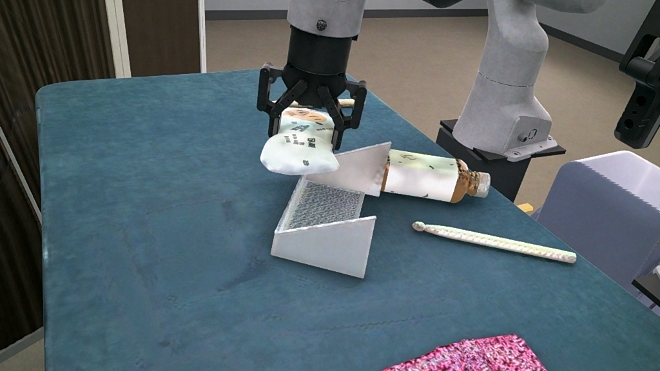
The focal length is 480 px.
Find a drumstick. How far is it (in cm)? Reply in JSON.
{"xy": [537, 250], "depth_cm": 68.8}
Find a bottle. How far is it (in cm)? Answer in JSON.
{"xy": [456, 180], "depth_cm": 75.7}
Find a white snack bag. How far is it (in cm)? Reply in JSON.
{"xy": [301, 145], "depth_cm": 61.7}
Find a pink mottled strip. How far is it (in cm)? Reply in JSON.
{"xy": [479, 362], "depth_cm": 52.2}
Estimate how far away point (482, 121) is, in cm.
93.5
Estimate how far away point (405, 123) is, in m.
1.026
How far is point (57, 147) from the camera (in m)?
0.794
